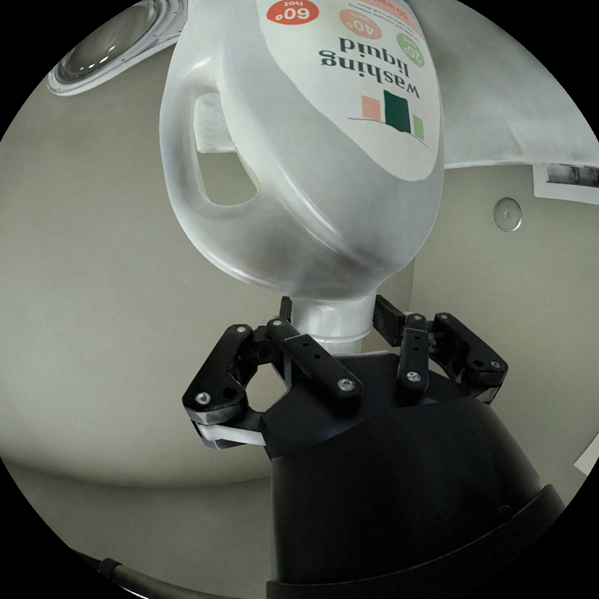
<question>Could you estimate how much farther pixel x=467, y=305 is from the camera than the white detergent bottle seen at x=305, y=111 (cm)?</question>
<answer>59.5</answer>
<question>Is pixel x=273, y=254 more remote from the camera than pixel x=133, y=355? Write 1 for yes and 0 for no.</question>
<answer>0</answer>
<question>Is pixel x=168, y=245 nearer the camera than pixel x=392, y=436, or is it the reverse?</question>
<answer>pixel x=392, y=436</answer>
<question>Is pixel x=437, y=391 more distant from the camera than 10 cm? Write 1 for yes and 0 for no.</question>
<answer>0</answer>
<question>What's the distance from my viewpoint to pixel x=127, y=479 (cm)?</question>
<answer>75.1</answer>
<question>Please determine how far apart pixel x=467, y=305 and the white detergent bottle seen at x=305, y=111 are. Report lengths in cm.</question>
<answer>84.2</answer>
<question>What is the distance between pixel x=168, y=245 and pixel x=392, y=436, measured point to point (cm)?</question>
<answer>70.5</answer>
